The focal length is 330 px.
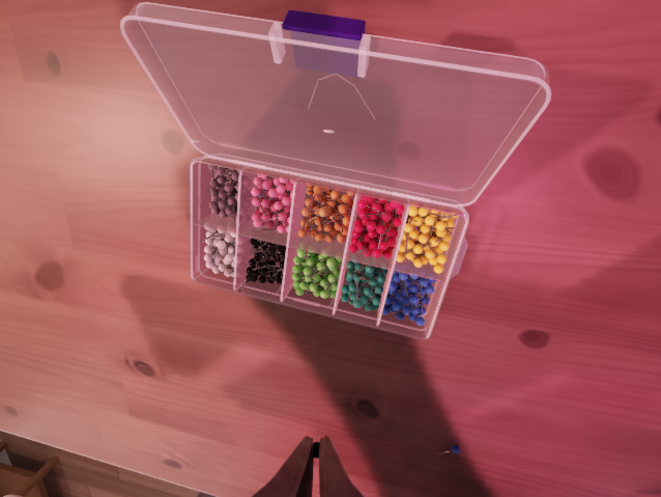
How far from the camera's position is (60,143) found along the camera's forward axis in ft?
0.595

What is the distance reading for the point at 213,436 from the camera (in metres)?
0.246

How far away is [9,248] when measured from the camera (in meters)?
0.217

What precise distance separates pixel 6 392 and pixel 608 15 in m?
0.452

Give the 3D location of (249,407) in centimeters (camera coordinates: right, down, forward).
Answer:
(-5.6, 10.9, 22.8)

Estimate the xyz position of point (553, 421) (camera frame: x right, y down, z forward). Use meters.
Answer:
(0.124, 0.096, 0.185)

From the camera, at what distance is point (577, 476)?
0.641 ft

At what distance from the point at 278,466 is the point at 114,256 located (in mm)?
186

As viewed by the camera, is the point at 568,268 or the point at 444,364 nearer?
the point at 568,268

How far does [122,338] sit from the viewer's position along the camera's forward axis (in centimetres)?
22.7

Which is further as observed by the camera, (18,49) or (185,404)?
(185,404)

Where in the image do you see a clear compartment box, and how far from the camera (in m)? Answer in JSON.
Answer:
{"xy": [254, 73], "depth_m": 0.102}

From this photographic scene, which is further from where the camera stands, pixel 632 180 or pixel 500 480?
pixel 500 480

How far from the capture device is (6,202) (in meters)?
0.204

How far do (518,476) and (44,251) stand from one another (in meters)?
0.329

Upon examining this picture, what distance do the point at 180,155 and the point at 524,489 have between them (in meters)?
0.281

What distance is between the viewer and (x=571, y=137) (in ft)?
0.441

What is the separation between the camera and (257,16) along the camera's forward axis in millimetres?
140
